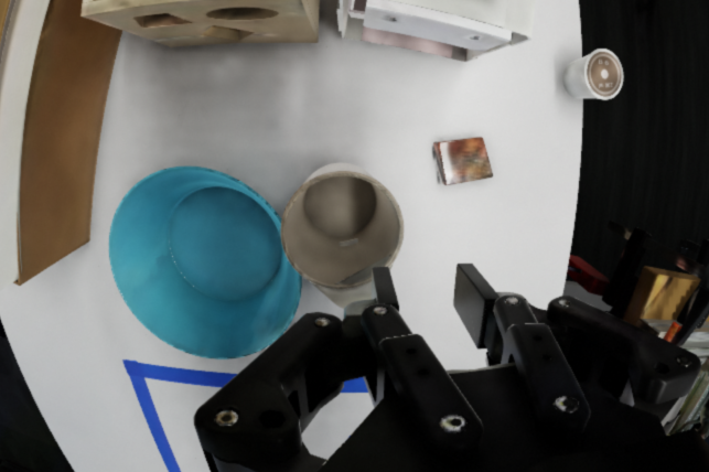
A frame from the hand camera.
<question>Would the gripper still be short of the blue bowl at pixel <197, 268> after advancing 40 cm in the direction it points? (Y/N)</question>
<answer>N</answer>
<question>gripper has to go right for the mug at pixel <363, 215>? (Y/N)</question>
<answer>N</answer>
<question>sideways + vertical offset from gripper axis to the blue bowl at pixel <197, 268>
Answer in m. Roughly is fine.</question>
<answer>Left 0.18 m and down 0.08 m</answer>
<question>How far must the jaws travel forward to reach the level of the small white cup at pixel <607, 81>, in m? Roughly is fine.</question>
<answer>Around 0.14 m</answer>
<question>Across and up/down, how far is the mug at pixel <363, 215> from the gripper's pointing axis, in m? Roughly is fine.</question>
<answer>Left 0.02 m and down 0.02 m</answer>
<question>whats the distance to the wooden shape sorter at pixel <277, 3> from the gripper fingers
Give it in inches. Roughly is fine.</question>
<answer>Around 7 in</answer>
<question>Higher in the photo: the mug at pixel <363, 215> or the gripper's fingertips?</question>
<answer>The mug at pixel <363, 215></answer>
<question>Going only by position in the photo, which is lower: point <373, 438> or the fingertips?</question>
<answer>Point <373, 438></answer>
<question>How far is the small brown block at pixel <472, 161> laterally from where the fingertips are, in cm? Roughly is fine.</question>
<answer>Right 8 cm</answer>
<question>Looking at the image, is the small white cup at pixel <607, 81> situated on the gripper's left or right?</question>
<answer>Right</answer>
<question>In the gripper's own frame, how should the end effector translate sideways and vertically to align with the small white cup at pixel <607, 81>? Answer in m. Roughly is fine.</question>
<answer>Right 0.20 m and up 0.12 m</answer>
